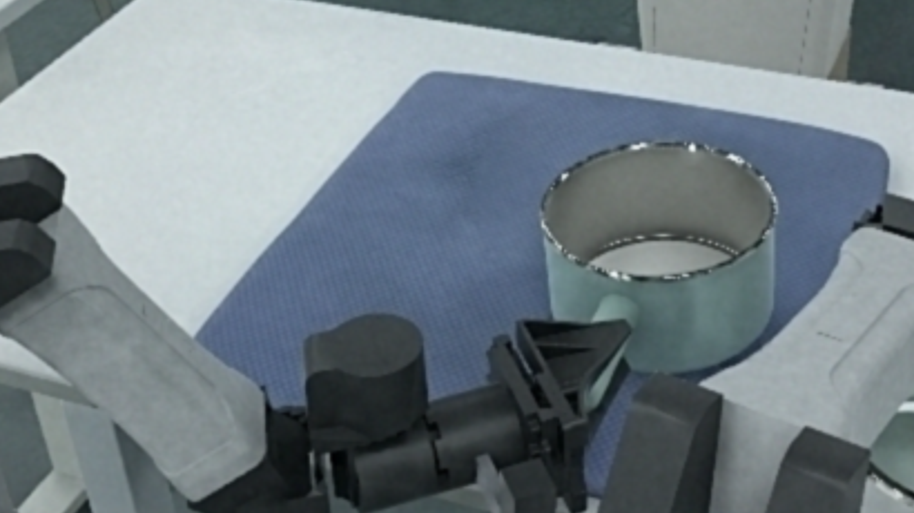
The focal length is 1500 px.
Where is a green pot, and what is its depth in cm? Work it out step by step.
Location: (636, 215)
Edges: (550, 297), (775, 216)
Apparent size = √((775 - 550)² + (297 - 216)²) = 239 px
Physical size ≈ 17.4 cm
Distance from the camera = focal length · physical size / apparent size = 1500 · 17.4 / 239 = 109.2 cm
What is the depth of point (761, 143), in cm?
130.7
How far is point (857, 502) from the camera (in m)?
0.55
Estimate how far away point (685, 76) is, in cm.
143.9
